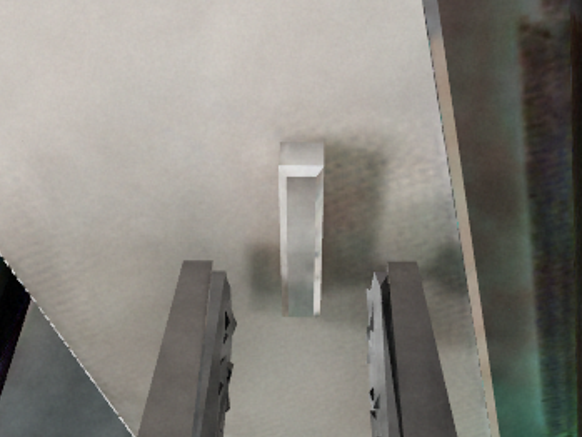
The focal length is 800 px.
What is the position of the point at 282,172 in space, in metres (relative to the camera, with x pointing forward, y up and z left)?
(0.106, 0.006, 0.001)

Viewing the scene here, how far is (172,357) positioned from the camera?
10.6 cm

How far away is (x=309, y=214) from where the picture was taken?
4.35 inches

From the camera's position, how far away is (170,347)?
4.20 inches

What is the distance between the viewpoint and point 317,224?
4.41 inches

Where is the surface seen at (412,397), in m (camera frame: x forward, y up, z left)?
(0.100, -0.023, -0.015)

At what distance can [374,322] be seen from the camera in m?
0.11

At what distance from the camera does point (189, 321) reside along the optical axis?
4.33 inches

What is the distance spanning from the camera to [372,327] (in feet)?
0.37

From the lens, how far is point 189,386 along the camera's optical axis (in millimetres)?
102

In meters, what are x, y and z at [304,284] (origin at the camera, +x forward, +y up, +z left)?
(0.120, -0.010, -0.002)

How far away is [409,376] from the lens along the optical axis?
0.336 feet

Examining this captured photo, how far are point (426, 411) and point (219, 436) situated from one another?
0.091ft
